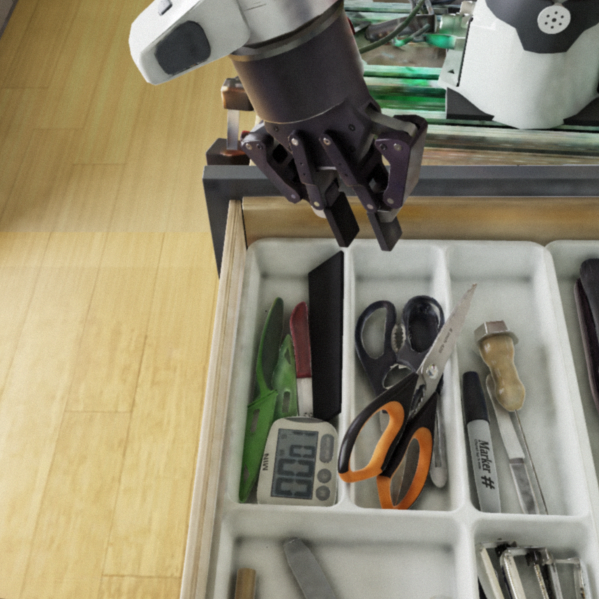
**Question:** Please tell me the depth of the red paring knife at (302, 326) as seen from the camera. I need it in mm.
**Answer:** about 754 mm

**Question:** Please tell me the depth of point (21, 340) as seen from the camera. I need it in mm.
**Answer:** about 1686 mm

**Question:** Please tell me the depth of the green knife at (269, 341) as seen from the camera. I need it in mm.
**Answer:** about 737 mm

**Question:** Please tell me the depth of the long black slab at (322, 286) as seen from the camera. I need it in mm.
**Answer:** about 765 mm

**Question:** Please tell me the depth of point (484, 519) as seen from the camera. I need it in mm.
**Answer:** about 594 mm

**Question:** Please tell me the depth of point (173, 273) as seen from the camera. I need it in mm.
**Answer:** about 1787 mm

**Question:** What's the camera's distance to point (494, 141)? I need it in mm.
**Answer:** about 832 mm

